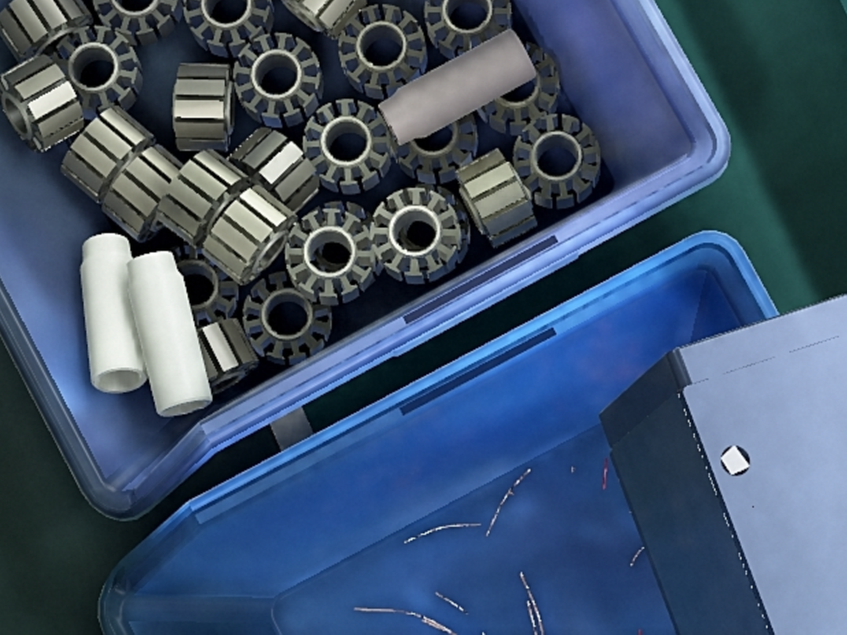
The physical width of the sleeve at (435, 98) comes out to 1.1 cm.
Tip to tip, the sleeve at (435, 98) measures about 3.1 cm.
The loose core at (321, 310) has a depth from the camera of 73.5 cm.
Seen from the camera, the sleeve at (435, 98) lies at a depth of 73.1 cm.
